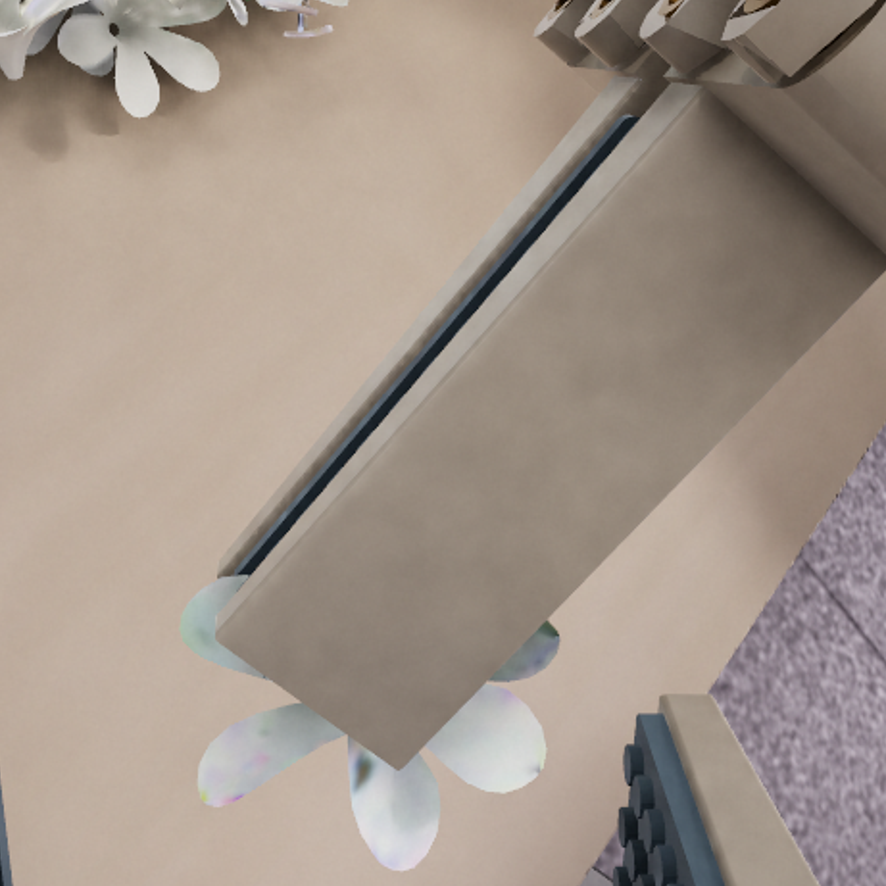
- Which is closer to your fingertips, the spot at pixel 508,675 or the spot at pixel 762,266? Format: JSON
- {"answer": "spot at pixel 508,675"}
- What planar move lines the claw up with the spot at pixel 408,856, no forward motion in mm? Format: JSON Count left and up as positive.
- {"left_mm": -9, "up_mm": -17}
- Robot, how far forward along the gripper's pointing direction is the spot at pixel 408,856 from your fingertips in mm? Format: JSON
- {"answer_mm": 11}
